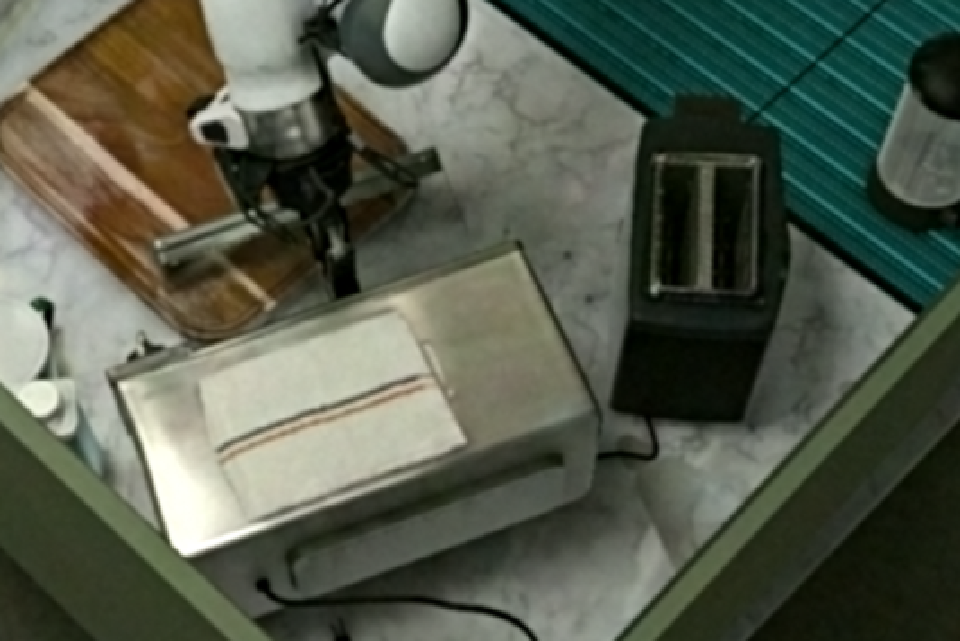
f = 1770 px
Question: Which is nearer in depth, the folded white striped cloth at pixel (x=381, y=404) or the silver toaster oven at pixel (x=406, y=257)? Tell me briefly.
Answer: the folded white striped cloth

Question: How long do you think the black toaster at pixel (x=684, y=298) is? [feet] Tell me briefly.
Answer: It's about 1.0 feet long.

